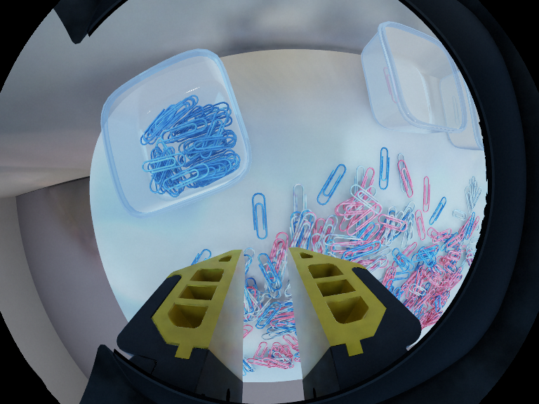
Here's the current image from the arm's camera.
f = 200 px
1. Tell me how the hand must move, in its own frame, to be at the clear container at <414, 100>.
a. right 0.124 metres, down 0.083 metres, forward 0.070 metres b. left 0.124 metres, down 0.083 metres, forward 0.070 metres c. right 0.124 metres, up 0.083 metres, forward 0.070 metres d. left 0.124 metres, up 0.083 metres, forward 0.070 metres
c
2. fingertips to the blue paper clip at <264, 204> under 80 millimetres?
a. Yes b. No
a
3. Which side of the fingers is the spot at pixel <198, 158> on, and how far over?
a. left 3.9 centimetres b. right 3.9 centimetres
a
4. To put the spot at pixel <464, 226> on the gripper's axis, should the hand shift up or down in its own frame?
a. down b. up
a
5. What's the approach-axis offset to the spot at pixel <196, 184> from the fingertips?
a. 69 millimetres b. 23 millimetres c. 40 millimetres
c
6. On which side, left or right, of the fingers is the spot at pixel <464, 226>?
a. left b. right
b
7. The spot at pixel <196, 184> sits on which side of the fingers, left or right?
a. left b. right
a
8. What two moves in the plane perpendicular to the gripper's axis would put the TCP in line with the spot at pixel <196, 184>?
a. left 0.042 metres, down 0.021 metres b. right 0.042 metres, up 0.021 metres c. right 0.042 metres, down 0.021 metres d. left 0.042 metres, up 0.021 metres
d
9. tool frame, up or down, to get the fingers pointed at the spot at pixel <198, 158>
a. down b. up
b
